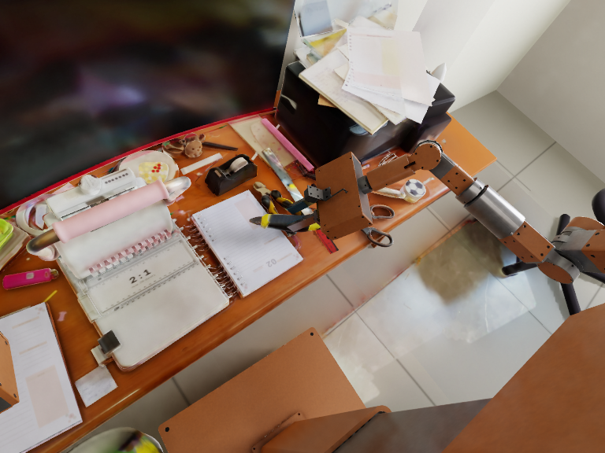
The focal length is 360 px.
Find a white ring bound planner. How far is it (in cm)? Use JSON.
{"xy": [235, 252], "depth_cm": 75.4}
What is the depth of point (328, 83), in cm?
78.6
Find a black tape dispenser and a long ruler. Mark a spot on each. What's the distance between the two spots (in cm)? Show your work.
Black tape dispenser: pixel (220, 177), depth ~ 80.0 cm
Long ruler: pixel (294, 193), depth ~ 88.2 cm
Gap in the image plane ~ 16.6 cm
Depth gap = 88.2 - 80.0 = 8.2 cm
Straight-line distance = sqrt(gap in the image plane**2 + depth gap**2) = sqrt(16.6**2 + 8.2**2) = 18.5 cm
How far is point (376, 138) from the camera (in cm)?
89.3
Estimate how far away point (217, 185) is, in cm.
80.8
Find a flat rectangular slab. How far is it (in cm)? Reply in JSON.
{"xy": [259, 133], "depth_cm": 95.3}
